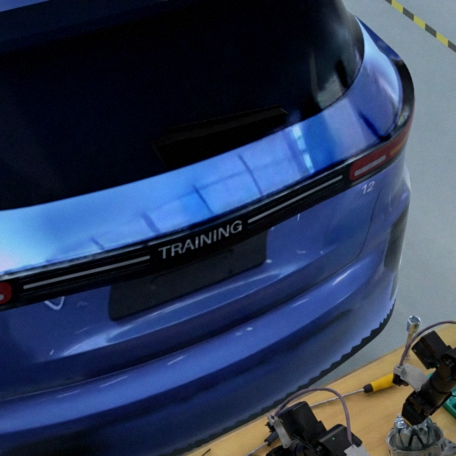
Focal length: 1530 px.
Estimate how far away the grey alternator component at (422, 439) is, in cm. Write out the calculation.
Real size ≈ 13.7 cm
Edges: (389, 455), (442, 431)
Apparent size = √((442 − 389)² + (455 − 431)²) = 58 px
Distance = focal length × real size ÷ apparent size = 1530 × 13.7 ÷ 58 = 361.4 cm
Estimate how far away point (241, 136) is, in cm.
363.3
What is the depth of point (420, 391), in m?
3.460
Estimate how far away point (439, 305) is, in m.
5.073
